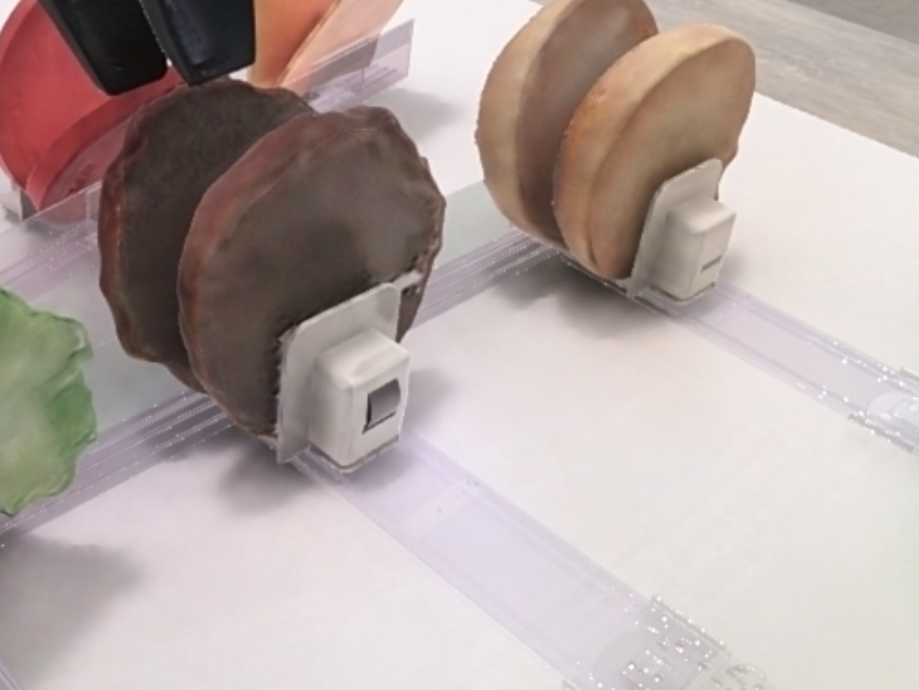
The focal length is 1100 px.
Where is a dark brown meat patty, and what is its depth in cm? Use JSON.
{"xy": [263, 278], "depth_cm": 26.9}
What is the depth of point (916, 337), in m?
0.39
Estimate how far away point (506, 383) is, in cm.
34.5
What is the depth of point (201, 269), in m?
0.26
